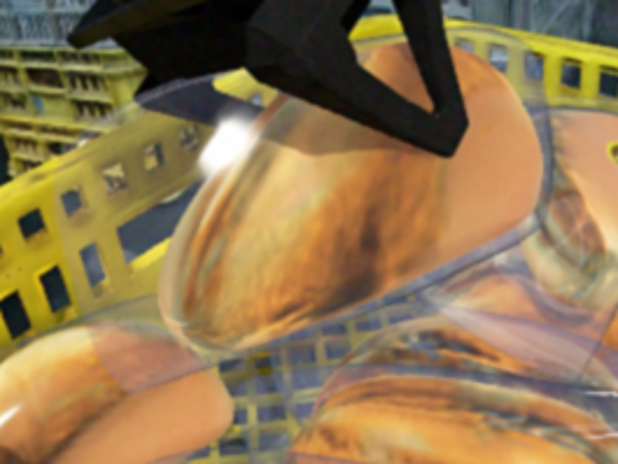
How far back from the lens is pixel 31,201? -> 0.308 m.
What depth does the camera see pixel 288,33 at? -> 0.153 m.
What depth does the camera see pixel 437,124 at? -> 0.207 m.
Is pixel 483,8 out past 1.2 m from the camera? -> No.
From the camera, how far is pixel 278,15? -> 0.152 m.
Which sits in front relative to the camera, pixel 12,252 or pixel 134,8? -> Pixel 134,8.
